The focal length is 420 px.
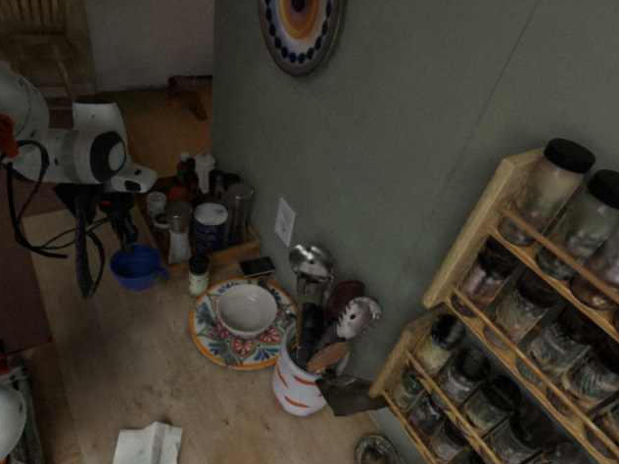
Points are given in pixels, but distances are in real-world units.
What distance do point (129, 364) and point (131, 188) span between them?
38.1 cm

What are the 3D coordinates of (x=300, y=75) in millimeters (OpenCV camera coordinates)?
(-16, -291, 779)

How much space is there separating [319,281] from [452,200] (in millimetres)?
329

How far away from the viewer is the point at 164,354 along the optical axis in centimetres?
94.8

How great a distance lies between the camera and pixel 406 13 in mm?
581

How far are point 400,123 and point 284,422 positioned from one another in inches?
25.55

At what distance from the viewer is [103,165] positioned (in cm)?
74.0

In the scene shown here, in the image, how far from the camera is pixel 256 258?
1171mm

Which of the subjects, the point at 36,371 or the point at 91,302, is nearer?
the point at 36,371

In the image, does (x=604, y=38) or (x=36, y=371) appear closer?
(x=604, y=38)

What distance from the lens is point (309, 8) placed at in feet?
2.364

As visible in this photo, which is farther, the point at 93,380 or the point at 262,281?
the point at 262,281

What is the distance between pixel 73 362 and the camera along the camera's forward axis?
0.899 meters

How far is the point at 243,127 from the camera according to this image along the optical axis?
1116 millimetres

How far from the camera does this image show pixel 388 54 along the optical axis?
628 millimetres

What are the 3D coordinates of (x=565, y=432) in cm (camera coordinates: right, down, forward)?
(33.5, 26.1, 53.5)

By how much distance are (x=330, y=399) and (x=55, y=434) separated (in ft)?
1.858
